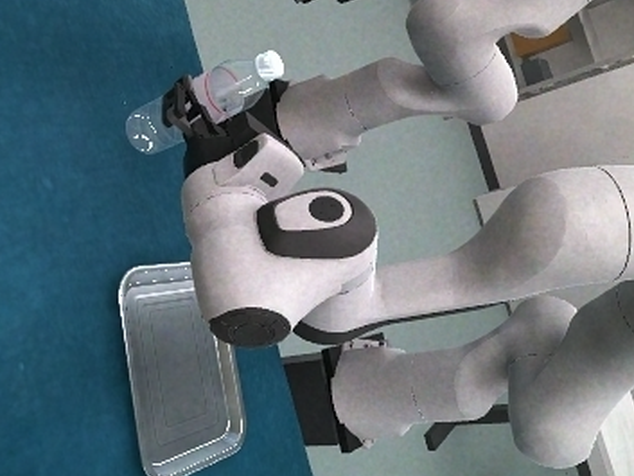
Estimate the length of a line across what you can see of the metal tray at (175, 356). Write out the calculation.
Physical size ~ 25.8 cm
Edge pixels: (168, 264), (197, 470)
Size in the image = sqrt((197 - 168)**2 + (470 - 264)**2) = 208 px
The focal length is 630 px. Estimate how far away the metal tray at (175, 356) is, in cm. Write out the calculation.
Depth = focal length * physical size / size in the image = 630 * 25.8 / 208 = 78.1 cm
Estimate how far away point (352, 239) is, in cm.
55.5
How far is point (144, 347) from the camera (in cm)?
78.6
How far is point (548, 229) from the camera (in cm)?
56.0
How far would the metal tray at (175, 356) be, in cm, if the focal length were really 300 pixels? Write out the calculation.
Depth = focal length * physical size / size in the image = 300 * 25.8 / 208 = 37.2 cm
